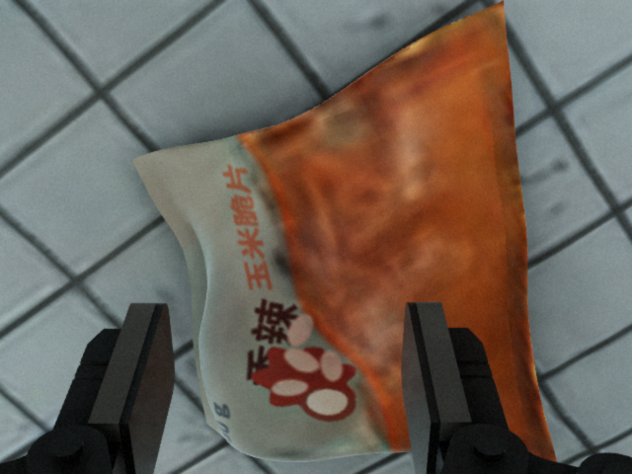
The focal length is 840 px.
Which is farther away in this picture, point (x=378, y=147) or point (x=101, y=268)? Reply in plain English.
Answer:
That would be point (x=101, y=268).
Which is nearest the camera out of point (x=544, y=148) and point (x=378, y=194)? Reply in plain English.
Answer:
That would be point (x=378, y=194).
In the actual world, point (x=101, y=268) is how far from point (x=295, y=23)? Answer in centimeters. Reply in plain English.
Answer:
Around 9.2 cm.
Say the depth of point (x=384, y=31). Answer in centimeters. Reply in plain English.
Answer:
Its depth is about 21.3 cm.
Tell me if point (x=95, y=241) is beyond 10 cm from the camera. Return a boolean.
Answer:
True
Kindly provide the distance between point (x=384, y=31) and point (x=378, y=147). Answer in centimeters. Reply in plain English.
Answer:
approx 3.5 cm
